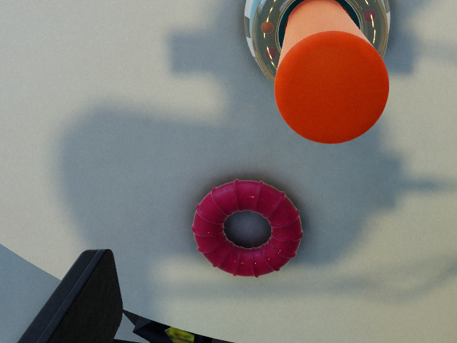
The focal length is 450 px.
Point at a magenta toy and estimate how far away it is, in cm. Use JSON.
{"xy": [260, 261], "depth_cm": 39.6}
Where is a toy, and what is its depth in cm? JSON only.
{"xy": [349, 73], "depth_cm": 15.4}
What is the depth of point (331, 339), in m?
0.459
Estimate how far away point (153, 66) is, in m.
0.350
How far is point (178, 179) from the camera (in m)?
0.388
